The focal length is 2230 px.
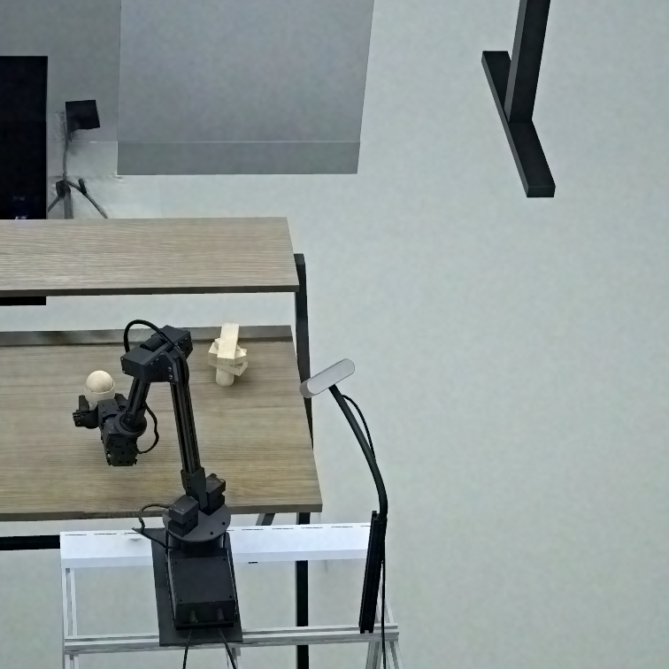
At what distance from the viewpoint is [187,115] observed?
17.777ft

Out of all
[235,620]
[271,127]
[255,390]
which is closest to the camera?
[235,620]

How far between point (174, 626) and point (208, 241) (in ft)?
2.671

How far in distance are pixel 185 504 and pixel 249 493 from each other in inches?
9.63

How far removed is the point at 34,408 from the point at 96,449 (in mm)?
145

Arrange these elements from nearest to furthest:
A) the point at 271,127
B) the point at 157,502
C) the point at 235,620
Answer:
the point at 235,620 < the point at 157,502 < the point at 271,127

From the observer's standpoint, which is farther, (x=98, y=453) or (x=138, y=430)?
(x=98, y=453)

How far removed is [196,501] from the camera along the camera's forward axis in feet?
10.967

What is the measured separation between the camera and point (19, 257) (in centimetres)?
378.3

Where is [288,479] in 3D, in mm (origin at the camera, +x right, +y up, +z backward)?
(-73, -233, -3598)

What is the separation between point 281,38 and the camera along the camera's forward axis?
5315mm

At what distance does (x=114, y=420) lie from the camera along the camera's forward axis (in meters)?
3.376

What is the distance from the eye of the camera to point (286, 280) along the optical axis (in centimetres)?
379.3

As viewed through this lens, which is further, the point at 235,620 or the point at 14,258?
the point at 14,258

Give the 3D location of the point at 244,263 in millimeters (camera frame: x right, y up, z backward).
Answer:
(-154, 122, -3822)

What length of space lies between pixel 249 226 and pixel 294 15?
148.8 cm

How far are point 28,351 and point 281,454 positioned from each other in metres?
0.490

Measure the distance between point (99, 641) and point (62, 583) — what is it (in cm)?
15.2

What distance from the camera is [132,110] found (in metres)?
5.389

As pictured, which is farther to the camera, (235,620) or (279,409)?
(279,409)

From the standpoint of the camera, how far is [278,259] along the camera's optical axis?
3837 millimetres

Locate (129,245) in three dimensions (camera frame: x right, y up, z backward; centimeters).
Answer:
(-35.2, 15.3, -383.5)

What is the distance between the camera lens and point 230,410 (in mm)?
3720
